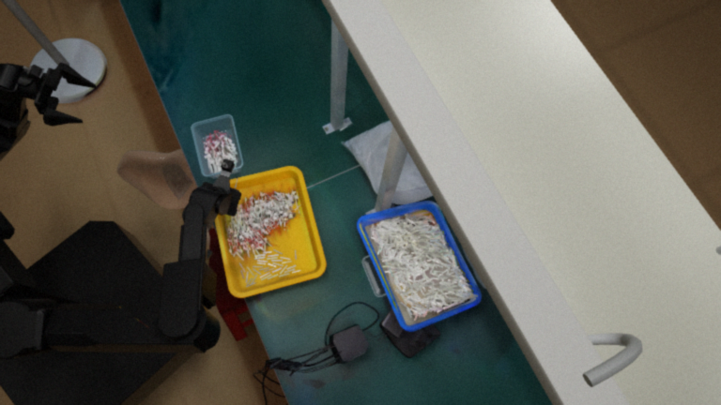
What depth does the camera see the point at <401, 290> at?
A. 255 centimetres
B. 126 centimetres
B
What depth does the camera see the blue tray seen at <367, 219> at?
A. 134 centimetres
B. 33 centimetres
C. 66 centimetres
A
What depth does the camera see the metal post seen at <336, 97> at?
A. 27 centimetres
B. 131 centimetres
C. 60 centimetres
B
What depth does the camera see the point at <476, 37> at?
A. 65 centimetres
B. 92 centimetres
B
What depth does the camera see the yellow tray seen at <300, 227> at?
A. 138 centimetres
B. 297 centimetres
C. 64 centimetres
A
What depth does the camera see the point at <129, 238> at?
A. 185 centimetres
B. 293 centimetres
A
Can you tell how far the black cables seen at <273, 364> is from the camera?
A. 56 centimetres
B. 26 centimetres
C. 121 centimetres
C
